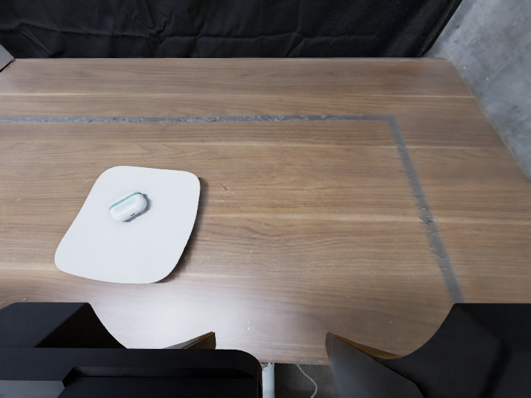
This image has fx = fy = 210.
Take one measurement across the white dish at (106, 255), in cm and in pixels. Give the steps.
Physical size ≈ 21.9 cm
Edge pixels: (117, 282), (137, 166)
Apparent size = √((137 − 117)² + (282 − 166)²) = 118 px
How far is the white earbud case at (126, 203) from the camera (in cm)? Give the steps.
Physical size ≈ 4.2 cm
Edge pixels: (122, 196), (133, 216)
Apparent size = √((133 − 122)² + (216 − 196)²) = 23 px
Depth = focal length × physical size ÷ apparent size = 210 × 4.2 ÷ 23 = 38.3 cm
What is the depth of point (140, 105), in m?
0.543
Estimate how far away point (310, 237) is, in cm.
37.1
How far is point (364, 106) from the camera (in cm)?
52.4
